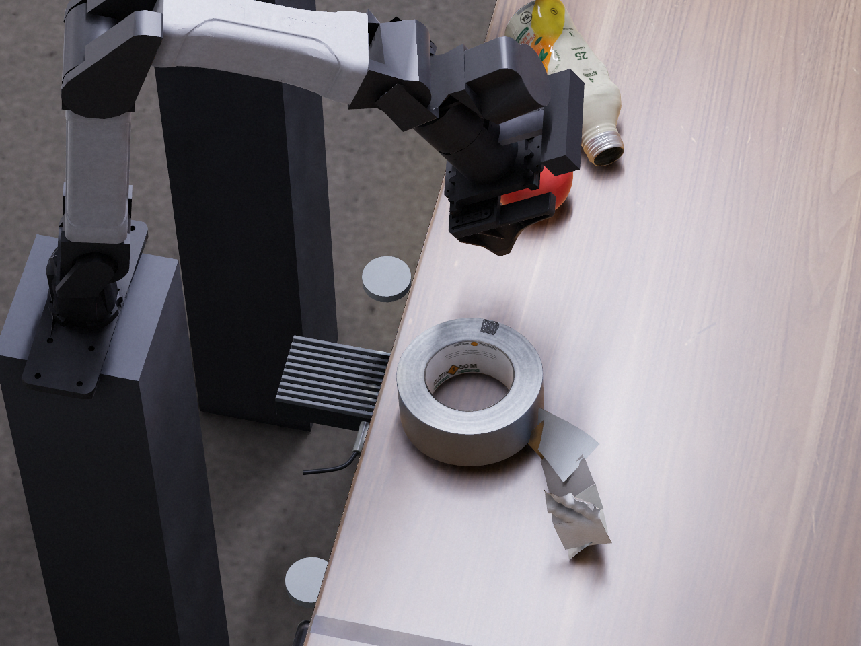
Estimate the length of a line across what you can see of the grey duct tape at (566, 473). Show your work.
Physical size ≈ 21.4 cm
Opposite edges: (407, 346), (594, 482)
Apparent size = √((594 - 407)² + (482 - 346)²) = 231 px
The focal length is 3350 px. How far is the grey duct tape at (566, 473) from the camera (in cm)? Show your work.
Depth = focal length · physical size / apparent size = 3350 · 21.4 / 231 = 310.3 cm
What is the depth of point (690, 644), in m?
2.928
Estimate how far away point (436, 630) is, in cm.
293.9
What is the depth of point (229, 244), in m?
3.784
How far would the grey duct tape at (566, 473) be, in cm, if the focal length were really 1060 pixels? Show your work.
Depth = focal length · physical size / apparent size = 1060 · 21.4 / 231 = 98.2 cm
